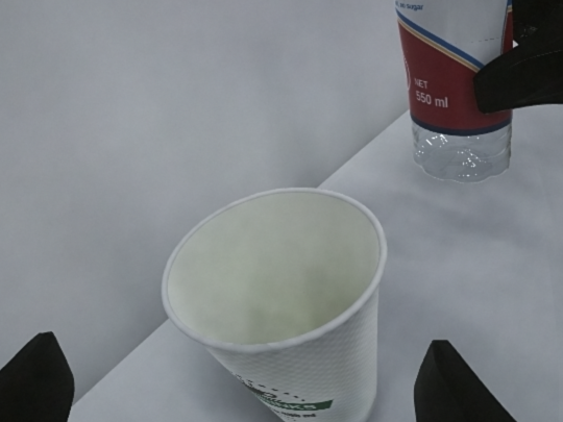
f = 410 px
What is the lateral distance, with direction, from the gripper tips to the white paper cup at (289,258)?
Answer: Right 17 millimeters.
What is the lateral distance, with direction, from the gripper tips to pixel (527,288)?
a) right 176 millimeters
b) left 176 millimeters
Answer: a) right 176 millimeters
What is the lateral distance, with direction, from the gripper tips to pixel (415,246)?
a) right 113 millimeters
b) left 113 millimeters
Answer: a) right 113 millimeters
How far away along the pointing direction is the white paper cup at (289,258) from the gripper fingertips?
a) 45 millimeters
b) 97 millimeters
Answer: b) 97 millimeters
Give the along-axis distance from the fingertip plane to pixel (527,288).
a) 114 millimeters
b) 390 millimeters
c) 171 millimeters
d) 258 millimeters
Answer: a) 114 millimeters
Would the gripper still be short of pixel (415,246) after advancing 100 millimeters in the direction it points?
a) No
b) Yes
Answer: b) Yes
